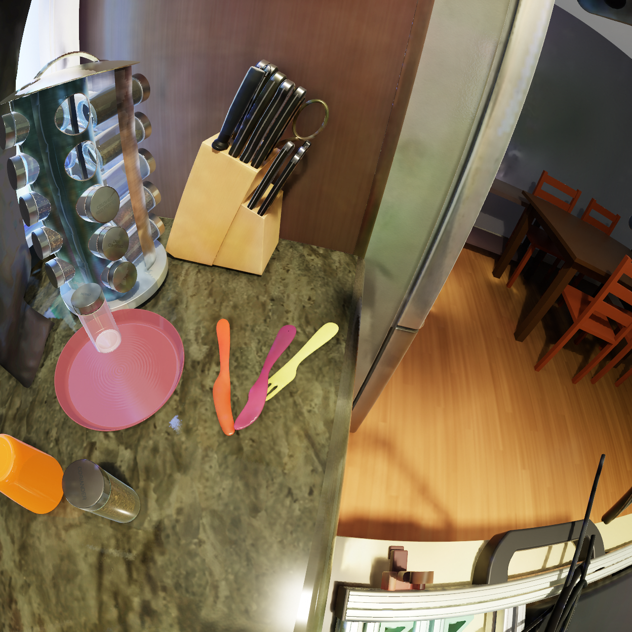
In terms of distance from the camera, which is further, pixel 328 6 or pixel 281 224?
pixel 281 224

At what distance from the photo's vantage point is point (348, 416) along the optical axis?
1.233ft

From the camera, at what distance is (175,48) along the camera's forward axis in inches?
13.88

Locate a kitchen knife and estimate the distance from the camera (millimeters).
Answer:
[258,110], 321 millimeters

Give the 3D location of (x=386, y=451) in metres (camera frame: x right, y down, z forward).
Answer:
(0.302, 0.582, 1.259)

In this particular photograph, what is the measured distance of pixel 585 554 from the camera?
256mm

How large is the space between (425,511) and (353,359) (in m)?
1.064

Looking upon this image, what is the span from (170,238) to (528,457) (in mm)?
1785

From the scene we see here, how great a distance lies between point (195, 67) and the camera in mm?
380

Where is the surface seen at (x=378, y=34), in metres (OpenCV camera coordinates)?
(0.088, -0.395, 0.317)

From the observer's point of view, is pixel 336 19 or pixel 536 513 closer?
pixel 336 19

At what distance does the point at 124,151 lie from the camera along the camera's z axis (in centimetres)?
30.6

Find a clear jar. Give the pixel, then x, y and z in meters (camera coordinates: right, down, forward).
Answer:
(106,329), at (-0.265, 0.017, 0.342)

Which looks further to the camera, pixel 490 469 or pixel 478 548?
pixel 490 469

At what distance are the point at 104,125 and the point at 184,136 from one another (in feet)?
0.602

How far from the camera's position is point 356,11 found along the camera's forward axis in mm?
296

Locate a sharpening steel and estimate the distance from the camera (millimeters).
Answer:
(229, 123), 340 millimeters

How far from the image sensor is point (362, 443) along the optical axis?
127.3 centimetres

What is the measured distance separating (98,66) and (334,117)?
34.1 cm

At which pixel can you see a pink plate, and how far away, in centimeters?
(153,352), 38.2 centimeters

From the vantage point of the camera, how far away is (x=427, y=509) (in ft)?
3.569
